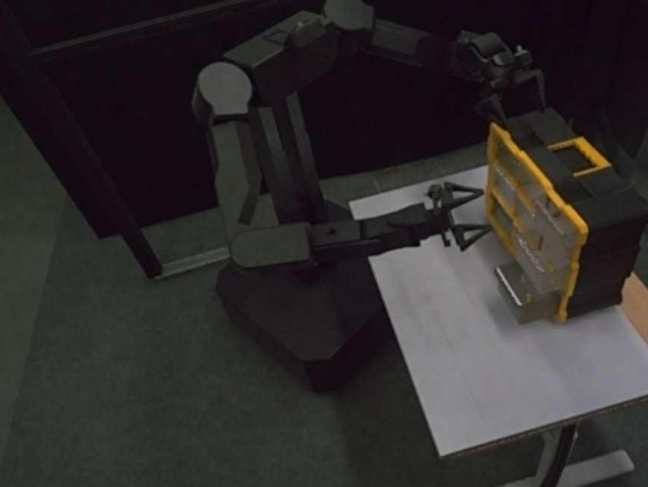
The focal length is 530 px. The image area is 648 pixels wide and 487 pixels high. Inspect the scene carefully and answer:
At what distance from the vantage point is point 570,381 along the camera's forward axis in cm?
109.2

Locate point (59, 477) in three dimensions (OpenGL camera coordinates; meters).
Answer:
(-0.898, -0.794, -1.844)

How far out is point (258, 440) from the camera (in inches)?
71.02

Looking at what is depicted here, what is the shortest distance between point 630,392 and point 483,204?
62.9cm

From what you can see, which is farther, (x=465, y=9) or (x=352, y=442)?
(x=465, y=9)

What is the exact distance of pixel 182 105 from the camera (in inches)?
88.42

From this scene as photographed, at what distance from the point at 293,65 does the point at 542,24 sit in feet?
5.218

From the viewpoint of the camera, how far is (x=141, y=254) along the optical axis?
7.453ft

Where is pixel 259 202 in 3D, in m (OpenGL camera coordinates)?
(-0.320, 0.204, -2.674)

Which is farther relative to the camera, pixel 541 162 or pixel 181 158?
pixel 181 158

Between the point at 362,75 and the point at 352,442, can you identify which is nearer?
the point at 352,442

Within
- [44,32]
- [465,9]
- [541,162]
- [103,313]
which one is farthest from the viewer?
[103,313]

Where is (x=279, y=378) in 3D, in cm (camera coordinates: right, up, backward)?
(-16.2, -49.5, -195.5)

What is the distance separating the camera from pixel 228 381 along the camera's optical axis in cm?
198.5

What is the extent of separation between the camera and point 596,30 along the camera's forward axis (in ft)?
6.731

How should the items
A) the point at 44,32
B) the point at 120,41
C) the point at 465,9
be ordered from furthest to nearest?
the point at 465,9
the point at 44,32
the point at 120,41

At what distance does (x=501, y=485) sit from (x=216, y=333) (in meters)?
1.186

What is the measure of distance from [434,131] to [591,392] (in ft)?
5.600

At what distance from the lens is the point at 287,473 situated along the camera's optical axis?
1710 millimetres

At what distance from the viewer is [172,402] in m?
1.969

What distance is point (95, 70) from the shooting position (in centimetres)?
210.7

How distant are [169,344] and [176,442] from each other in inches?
16.72

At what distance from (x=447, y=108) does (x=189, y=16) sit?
1.288 meters
